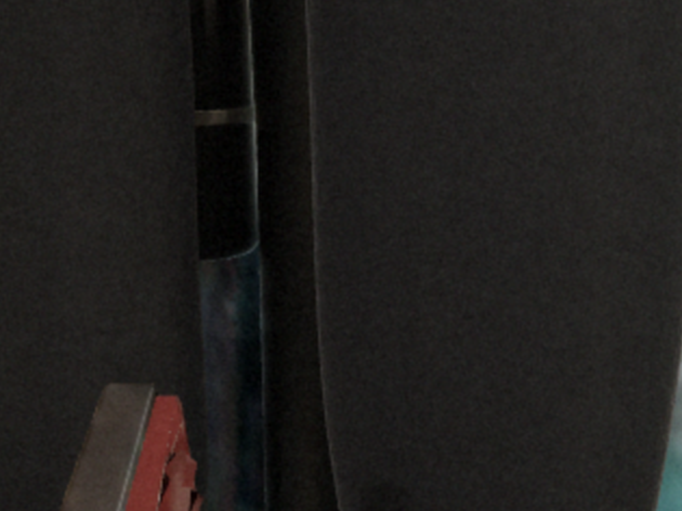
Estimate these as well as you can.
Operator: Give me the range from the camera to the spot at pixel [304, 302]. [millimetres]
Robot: 225 mm
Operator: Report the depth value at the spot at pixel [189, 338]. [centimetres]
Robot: 20.9 cm
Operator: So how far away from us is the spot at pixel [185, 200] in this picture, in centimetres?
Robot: 20.8 cm
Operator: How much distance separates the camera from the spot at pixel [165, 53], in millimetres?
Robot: 200 mm
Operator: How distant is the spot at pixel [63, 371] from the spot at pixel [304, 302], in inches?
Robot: 1.8 in
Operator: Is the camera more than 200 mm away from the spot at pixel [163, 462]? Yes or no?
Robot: No
